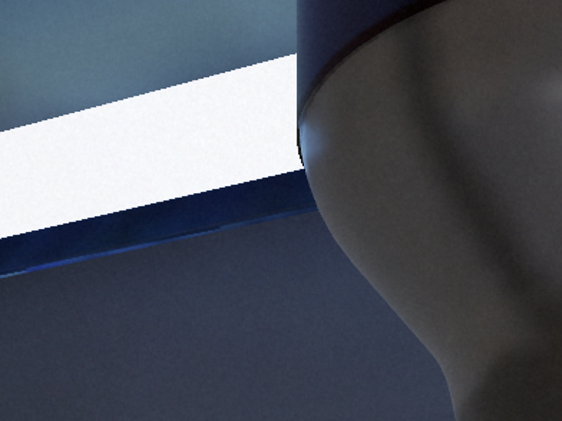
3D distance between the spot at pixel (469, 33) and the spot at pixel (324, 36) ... 0.023 metres.
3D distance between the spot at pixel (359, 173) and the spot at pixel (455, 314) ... 0.018 metres.
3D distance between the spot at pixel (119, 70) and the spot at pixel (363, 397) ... 0.157 metres.
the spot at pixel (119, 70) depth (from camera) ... 0.527 metres.
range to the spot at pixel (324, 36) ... 0.157 metres.
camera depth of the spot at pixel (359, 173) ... 0.153 metres.
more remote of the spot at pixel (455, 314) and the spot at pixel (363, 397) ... The spot at pixel (363, 397).
